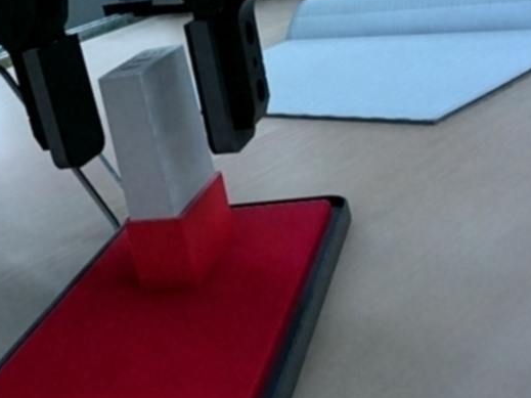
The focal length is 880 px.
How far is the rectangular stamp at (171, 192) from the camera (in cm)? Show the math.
True size ≈ 6.8 cm
Edge pixels: (139, 53), (193, 287)
Size in pixels = √((193 − 139)² + (287 − 53)²) = 240 px
Distance from the camera = focal length × true size ÷ size in pixels = 880 × 6.8 ÷ 240 = 24.9 cm
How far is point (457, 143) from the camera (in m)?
0.34
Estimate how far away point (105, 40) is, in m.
0.85
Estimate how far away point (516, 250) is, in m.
0.24
